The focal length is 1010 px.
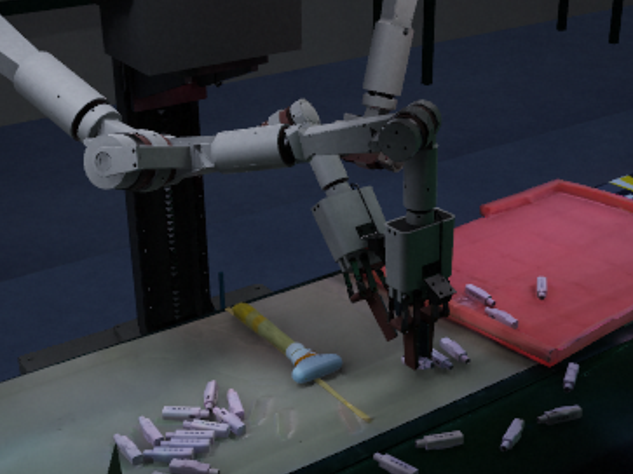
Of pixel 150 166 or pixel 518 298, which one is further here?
pixel 518 298

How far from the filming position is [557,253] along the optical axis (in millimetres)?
1612

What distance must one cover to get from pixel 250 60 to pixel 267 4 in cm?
9.0

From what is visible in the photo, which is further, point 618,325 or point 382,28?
point 382,28

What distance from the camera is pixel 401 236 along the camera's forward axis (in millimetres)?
1204

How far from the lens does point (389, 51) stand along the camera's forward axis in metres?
1.679

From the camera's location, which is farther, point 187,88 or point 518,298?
point 187,88

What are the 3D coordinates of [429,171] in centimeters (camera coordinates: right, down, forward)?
(13.3, -7.7, 119.2)

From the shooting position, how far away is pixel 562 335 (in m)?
1.379

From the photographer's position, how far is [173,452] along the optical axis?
1155 millimetres

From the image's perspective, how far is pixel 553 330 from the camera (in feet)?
4.567

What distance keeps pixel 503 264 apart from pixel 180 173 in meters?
0.560

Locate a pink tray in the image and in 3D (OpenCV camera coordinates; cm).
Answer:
[602,277], at (43.4, 6.2, 153.3)

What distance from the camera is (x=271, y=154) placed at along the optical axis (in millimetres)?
1211

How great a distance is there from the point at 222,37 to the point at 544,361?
2.210 feet

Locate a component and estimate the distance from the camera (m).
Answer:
[560,413], 1.222 m

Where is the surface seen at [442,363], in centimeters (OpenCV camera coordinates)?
(16.4, 16.5, 132.6)

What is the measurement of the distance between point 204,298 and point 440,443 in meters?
0.897

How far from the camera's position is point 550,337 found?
1.375 meters
